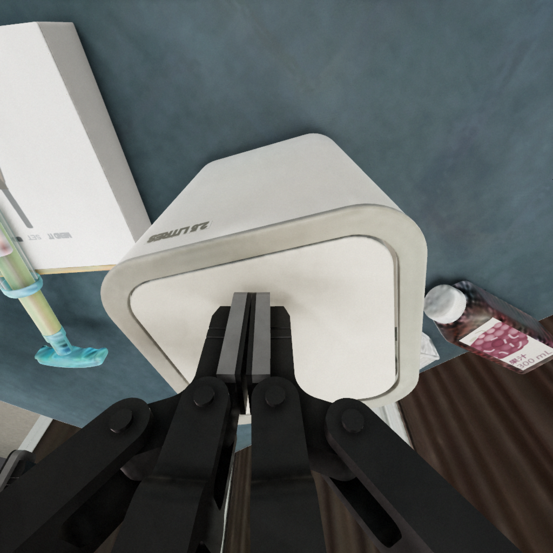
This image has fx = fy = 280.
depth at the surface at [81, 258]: 25.4 cm.
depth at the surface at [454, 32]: 18.9 cm.
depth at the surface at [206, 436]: 6.3 cm.
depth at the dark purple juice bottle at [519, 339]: 29.3 cm.
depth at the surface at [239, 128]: 22.5 cm.
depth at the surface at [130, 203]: 24.1 cm.
